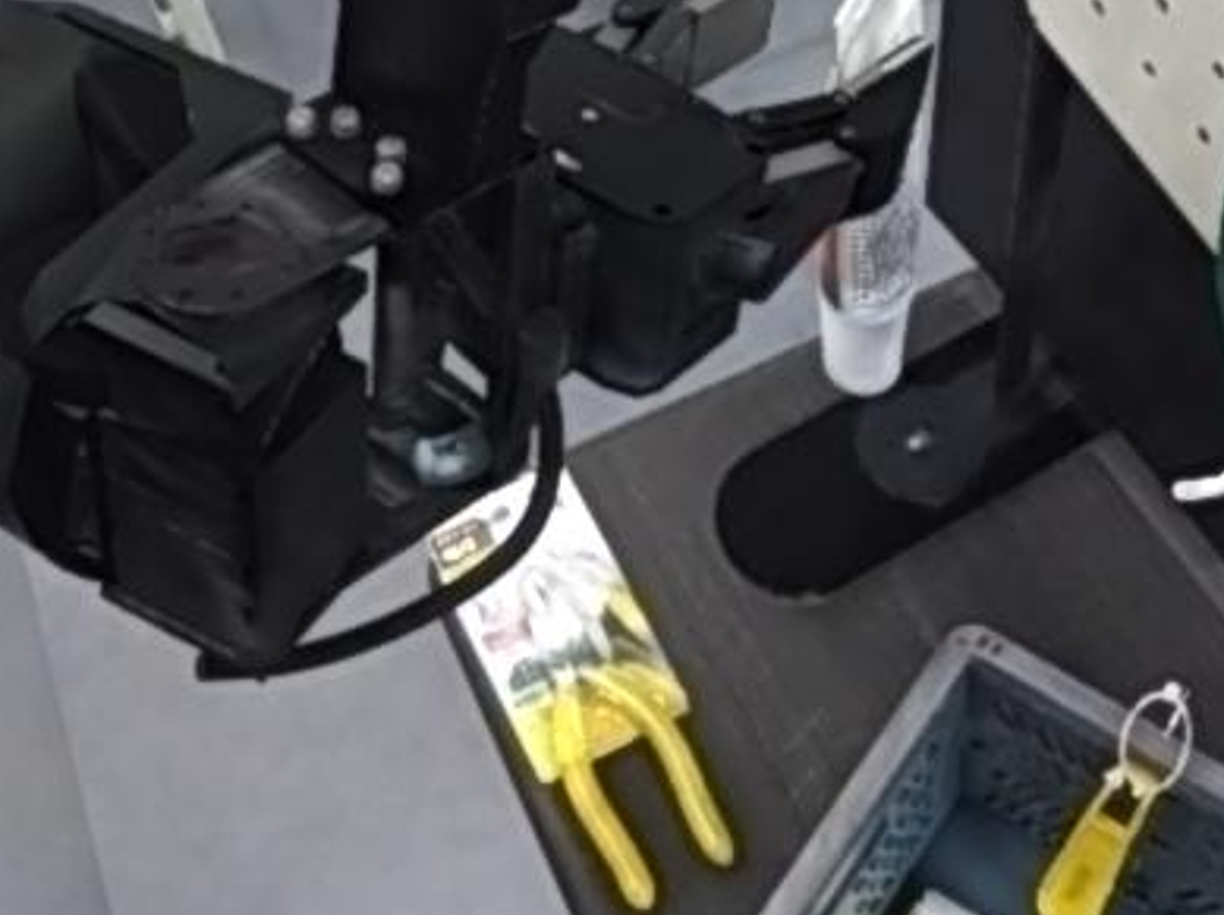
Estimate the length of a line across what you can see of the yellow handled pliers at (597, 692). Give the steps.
Physical size: about 7.0 cm
Edge pixels: (519, 732), (666, 659)
Size in the image = sqrt((666 - 519)^2 + (732 - 659)^2) = 164 px
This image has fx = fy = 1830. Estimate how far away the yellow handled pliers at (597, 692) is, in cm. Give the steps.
Depth = focal length * physical size / size in the image = 1830 * 7.0 / 164 = 78.1 cm
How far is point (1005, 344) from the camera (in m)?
0.796
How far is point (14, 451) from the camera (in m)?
0.352
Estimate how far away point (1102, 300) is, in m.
0.789
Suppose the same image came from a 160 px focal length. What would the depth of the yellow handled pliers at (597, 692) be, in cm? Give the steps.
Depth = focal length * physical size / size in the image = 160 * 7.0 / 164 = 6.8 cm
